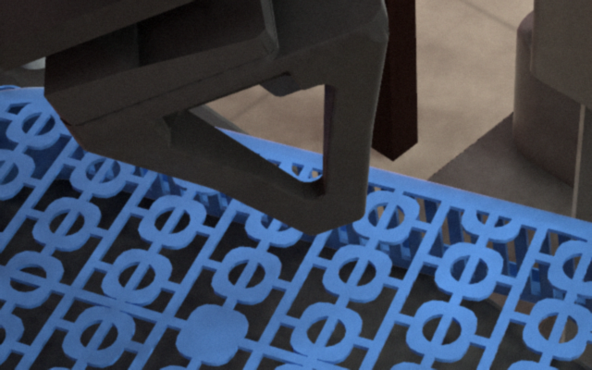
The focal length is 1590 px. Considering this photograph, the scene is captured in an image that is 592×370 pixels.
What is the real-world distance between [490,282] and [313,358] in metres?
0.061

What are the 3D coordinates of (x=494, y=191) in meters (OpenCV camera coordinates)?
(0.149, 0.005, 1.193)

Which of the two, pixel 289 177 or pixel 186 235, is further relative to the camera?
pixel 186 235

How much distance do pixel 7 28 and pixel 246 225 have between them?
0.734 ft

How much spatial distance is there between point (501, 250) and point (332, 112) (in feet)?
0.722

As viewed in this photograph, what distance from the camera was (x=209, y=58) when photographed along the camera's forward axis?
0.994 feet

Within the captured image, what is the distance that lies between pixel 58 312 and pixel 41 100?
9.9 centimetres

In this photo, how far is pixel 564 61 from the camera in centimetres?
84.2

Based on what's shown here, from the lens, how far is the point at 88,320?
0.486m

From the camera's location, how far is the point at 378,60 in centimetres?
31.2

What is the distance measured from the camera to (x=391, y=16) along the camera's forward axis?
1438 millimetres

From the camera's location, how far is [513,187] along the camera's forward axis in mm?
1194

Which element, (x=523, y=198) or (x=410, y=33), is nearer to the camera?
(x=523, y=198)

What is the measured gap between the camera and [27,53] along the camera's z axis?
29.2 cm

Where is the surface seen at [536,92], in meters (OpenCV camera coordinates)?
(0.176, -0.067, 1.157)

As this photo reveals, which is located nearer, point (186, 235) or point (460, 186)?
point (186, 235)

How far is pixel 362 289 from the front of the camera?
1.600 feet
